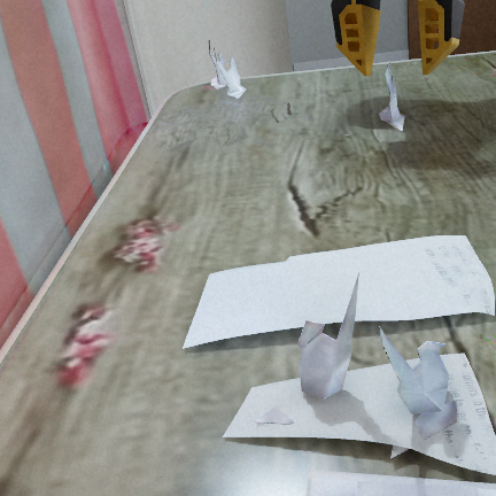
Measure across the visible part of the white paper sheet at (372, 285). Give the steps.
Real size ≈ 15.0 cm
Edge pixels: (198, 304), (487, 273)
Size in the image = √((487 - 198)² + (304 - 273)²) = 291 px
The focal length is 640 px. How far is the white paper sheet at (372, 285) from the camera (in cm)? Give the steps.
Depth = focal length · real size / size in the image = 640 · 15.0 / 291 = 33.0 cm
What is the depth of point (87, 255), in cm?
41.0
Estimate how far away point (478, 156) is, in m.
0.48
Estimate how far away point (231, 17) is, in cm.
166.6
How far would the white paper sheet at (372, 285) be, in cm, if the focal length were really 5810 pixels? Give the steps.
Depth = focal length · real size / size in the image = 5810 · 15.0 / 291 = 299.5 cm
